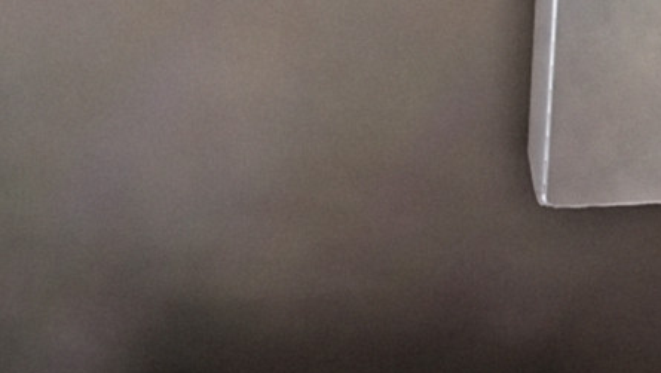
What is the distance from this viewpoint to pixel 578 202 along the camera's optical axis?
10.2 centimetres

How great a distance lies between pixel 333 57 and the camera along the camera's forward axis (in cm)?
10.3

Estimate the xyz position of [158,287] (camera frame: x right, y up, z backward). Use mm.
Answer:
(-15, -9, -117)

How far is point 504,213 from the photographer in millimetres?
111

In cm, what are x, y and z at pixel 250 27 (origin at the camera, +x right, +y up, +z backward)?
(-0.6, 1.2, -10.2)

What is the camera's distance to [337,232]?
0.370 feet

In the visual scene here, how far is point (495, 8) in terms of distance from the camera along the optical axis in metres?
0.10

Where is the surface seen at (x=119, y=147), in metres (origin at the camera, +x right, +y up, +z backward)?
(-0.017, 0.003, -0.109)

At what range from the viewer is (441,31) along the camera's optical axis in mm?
102

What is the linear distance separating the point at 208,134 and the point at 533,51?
0.091 feet

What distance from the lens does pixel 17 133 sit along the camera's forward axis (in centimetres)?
10.8

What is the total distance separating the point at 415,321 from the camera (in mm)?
118

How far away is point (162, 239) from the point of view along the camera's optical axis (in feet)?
0.37

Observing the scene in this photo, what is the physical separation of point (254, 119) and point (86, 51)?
1.4 centimetres
